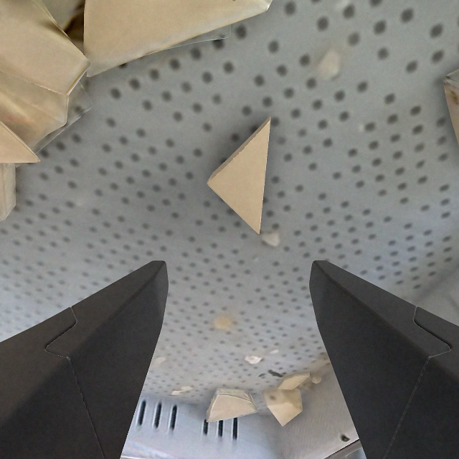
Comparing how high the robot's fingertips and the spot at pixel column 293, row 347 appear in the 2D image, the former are higher.
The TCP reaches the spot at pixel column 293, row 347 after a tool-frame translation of 4.8 cm to the right, 15.6 cm down and 10.3 cm forward.
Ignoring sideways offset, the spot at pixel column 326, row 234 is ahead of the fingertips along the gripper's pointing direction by 8.1 cm.
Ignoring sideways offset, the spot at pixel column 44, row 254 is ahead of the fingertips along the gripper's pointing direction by 8.6 cm.
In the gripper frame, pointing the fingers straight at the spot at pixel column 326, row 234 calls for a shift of 5.2 cm to the right and 3.8 cm down.
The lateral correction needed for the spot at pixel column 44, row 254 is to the left.
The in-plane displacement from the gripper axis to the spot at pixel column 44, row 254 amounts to 11.3 cm to the left and 5.5 cm down.
